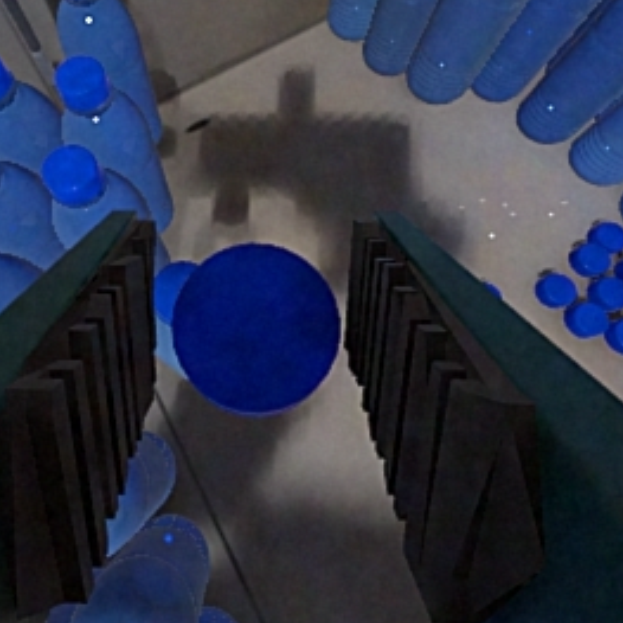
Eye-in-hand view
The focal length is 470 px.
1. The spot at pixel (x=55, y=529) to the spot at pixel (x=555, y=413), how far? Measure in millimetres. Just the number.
39
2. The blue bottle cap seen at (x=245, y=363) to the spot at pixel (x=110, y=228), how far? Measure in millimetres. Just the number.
29
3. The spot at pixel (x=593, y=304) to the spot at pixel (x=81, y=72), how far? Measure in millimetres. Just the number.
435
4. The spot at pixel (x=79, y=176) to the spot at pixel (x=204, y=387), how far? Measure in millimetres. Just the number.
187
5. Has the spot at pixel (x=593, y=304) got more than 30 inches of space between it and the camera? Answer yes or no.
no
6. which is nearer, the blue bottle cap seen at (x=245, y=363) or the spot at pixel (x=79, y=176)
blue bottle cap seen at (x=245, y=363)
